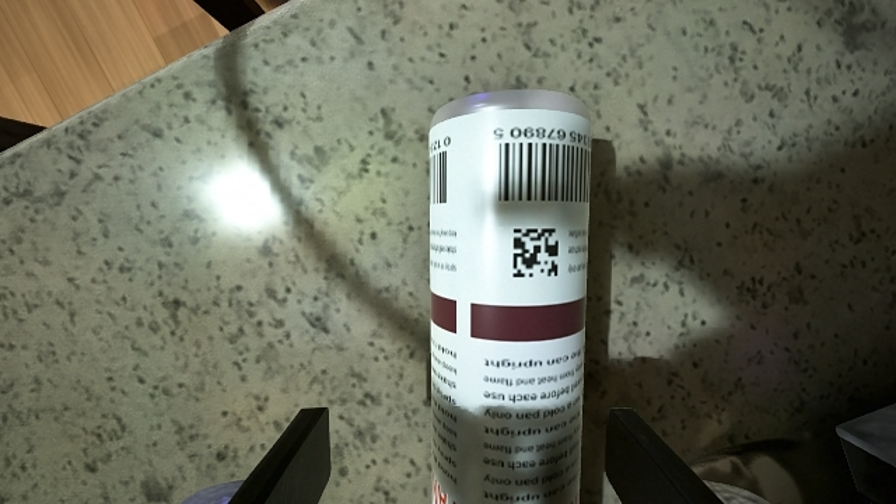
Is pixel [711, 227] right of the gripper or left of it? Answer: Confirmed: right.
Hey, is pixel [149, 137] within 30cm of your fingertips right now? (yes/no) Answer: Yes
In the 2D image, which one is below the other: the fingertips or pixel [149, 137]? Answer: The fingertips appear below pixel [149, 137] in the 2D image.
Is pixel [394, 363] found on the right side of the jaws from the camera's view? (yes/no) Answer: No
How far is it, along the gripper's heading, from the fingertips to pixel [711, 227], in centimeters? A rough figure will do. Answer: Approximately 4cm.
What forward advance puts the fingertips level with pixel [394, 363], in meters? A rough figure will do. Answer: I'd say 0.04m.
